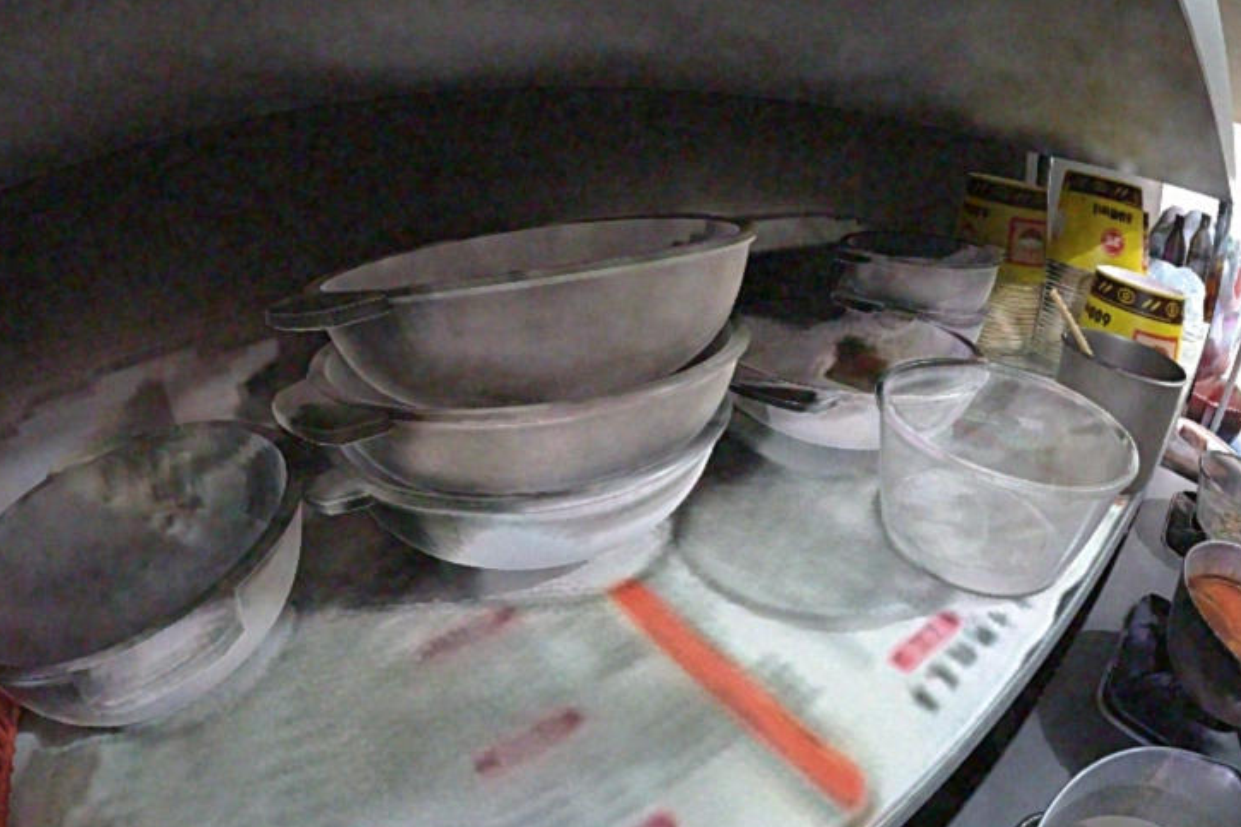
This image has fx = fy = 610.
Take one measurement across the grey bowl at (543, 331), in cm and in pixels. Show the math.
True size ~ 15.8 cm
Opposite edges: (332, 340), (739, 289)
Size in the image = sqrt((739 - 332)**2 + (340 - 289)**2) = 410 px
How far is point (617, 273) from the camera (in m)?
0.18
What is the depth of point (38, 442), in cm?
27.5
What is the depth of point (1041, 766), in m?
0.31
